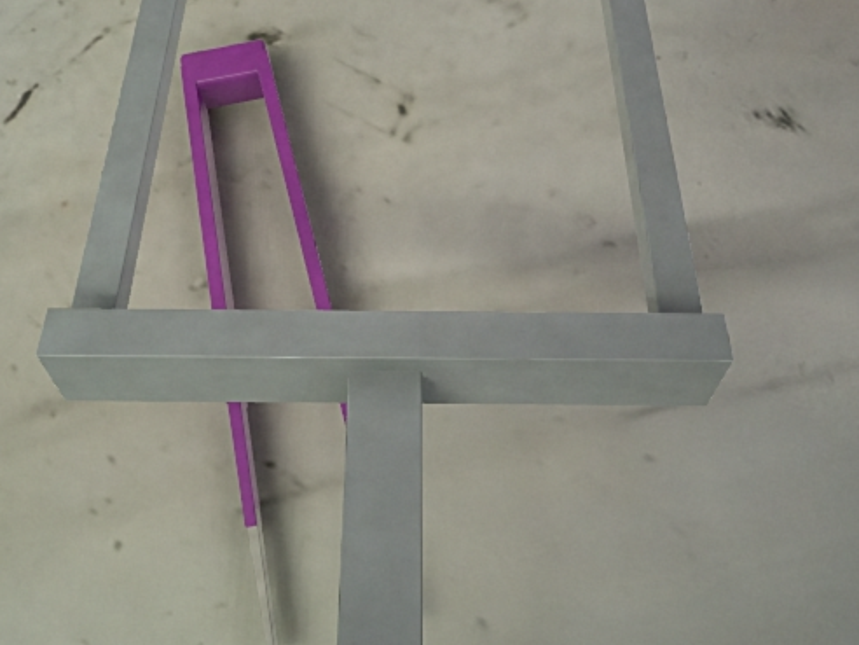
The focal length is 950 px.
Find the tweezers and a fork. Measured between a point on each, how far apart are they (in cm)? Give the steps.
Tweezers: pixel (206, 81), depth: about 23.3 cm
Fork: pixel (409, 364), depth: about 11.6 cm
Gap in the image plane: about 8.0 cm
Depth gap = 23.3 - 11.6 = 11.7 cm
Total distance = sqrt(gap in the image plane^2 + depth gap^2) = sqrt(8.0^2 + 11.7^2) = 14.2 cm
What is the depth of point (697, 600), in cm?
21.5
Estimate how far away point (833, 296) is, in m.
0.234
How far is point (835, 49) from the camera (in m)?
0.252
